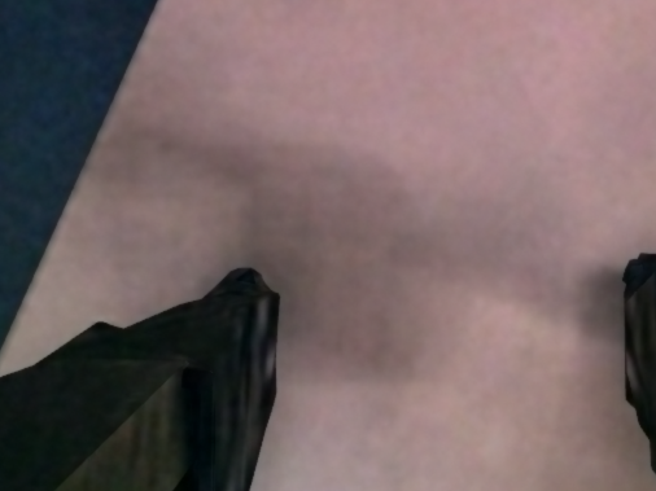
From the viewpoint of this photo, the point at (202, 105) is 139 millimeters away.
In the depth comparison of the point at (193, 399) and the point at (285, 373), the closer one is the point at (193, 399).
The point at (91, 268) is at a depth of 144 millimeters.
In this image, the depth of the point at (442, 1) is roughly 135 millimeters.
